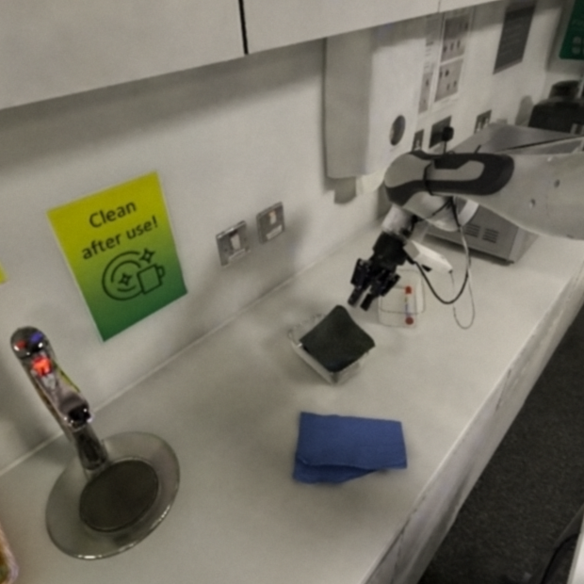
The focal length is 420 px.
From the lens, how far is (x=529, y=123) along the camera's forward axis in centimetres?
167.7

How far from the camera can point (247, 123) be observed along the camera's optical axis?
864 millimetres

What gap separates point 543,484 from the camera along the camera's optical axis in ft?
5.333

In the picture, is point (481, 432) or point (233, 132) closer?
point (233, 132)

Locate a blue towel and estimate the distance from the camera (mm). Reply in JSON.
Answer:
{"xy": [377, 441], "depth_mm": 784}

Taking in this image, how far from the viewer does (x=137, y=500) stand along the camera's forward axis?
708 millimetres

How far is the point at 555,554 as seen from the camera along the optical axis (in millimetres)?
922

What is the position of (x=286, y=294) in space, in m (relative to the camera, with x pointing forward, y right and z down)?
(1.147, -0.015, 0.004)

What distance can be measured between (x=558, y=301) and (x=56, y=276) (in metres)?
1.239

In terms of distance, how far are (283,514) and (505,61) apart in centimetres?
186.6

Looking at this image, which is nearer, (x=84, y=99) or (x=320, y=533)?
(x=84, y=99)

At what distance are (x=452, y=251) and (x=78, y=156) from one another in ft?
3.395

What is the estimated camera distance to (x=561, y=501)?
1.575 meters

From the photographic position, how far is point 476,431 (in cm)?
94.9

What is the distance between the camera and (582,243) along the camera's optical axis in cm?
127.3

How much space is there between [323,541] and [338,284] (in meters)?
0.651

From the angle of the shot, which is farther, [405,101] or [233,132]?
[405,101]

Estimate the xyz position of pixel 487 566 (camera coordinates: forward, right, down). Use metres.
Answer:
(1.425, 0.635, 0.891)
